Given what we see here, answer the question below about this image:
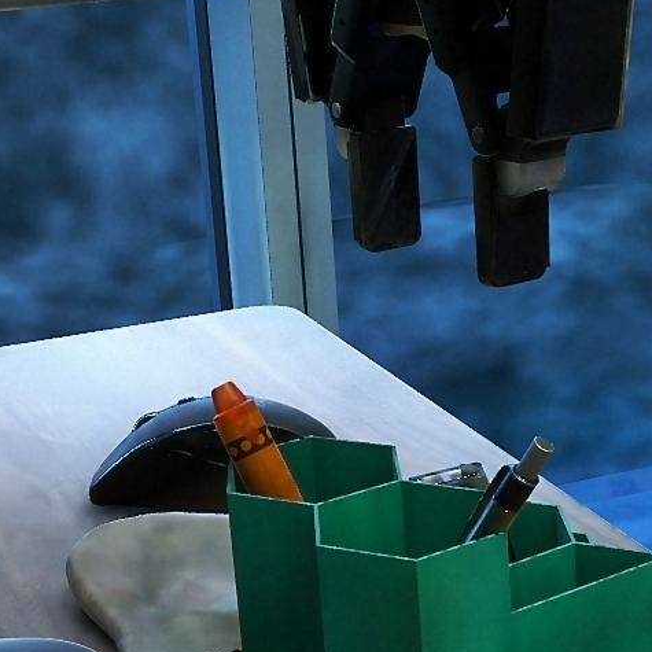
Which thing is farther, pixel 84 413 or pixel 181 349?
pixel 181 349

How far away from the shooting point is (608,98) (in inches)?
17.77

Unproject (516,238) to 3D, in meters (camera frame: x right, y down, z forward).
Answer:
(0.053, -0.025, 0.480)

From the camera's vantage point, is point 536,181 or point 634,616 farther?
point 634,616

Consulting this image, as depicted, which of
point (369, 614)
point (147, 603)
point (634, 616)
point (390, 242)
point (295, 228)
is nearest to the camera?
point (369, 614)

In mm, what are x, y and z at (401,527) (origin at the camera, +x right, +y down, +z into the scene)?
(23, 60, 509)

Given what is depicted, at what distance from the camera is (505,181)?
46.8 cm

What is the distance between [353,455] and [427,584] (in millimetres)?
96

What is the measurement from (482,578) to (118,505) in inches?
11.75

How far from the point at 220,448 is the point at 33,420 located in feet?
0.56

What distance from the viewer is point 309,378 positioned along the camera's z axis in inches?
34.87

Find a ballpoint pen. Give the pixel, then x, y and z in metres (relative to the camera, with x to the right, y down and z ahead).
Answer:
(487, 515), at (0.044, 0.051, 0.462)

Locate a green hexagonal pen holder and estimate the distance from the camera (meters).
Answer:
(579,645), 0.487 meters

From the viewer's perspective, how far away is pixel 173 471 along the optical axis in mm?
717

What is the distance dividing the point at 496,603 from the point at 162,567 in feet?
0.66

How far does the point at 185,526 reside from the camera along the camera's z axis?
2.143 feet

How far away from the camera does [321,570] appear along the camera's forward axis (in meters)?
0.46

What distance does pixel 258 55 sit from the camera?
1.46 meters

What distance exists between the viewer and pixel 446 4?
46.2 cm
